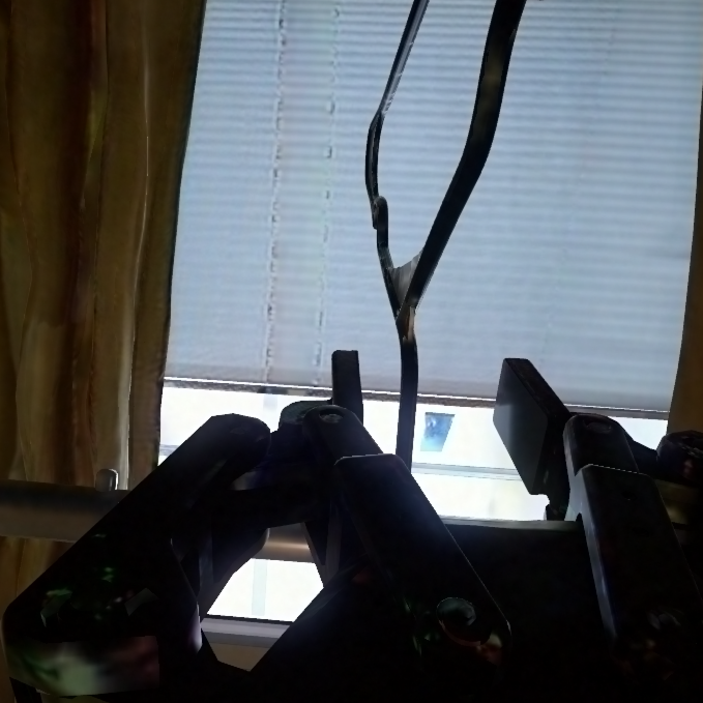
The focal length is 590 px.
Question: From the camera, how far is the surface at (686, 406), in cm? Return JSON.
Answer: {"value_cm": 101.6}

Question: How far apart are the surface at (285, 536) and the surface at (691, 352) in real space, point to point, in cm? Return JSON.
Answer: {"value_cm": 97.9}

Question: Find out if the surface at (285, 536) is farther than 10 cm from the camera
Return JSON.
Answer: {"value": true}

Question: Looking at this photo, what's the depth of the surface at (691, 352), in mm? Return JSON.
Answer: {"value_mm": 999}

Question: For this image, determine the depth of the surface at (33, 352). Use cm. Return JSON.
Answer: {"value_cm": 89.3}

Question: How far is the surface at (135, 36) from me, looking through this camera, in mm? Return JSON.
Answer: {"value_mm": 907}

